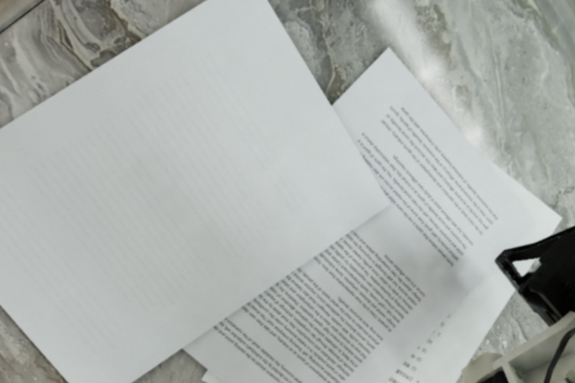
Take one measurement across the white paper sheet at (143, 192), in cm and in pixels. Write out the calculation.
Real span ≈ 21.1 cm
Opposite edges: (74, 82), (223, 319)
Apparent span = sqrt((223 - 74)^2 + (319 - 82)^2) = 280 px
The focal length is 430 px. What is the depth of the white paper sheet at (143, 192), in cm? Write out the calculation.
Depth = focal length * real span / apparent span = 430 * 21.1 / 280 = 32.4 cm
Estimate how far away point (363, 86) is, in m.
0.35
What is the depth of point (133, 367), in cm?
34.4
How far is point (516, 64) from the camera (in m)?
0.38
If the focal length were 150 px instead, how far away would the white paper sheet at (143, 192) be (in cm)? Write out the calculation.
Depth = focal length * real span / apparent span = 150 * 21.1 / 280 = 11.3 cm
